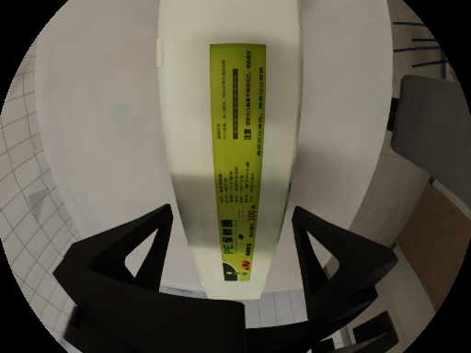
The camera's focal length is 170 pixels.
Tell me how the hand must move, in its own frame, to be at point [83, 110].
21.2 cm left, 8.7 cm up, 9.0 cm forward
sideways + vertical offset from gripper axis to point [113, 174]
17.7 cm left, 1.5 cm down
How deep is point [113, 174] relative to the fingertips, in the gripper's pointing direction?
around 9.0 cm
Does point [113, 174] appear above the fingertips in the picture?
yes
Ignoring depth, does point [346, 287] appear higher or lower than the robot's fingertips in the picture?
lower
